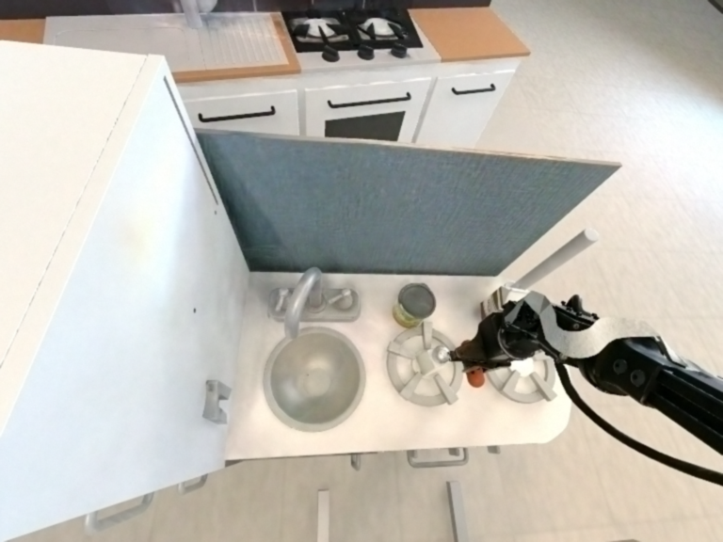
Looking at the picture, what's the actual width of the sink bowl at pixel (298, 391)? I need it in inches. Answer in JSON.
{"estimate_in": 6.4}
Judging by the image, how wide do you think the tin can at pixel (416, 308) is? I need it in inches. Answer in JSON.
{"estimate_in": 3.2}
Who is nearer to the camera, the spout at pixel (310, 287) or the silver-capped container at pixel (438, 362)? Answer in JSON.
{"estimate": "spout"}
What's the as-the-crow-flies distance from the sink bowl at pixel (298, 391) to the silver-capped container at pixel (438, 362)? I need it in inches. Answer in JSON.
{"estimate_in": 9.7}
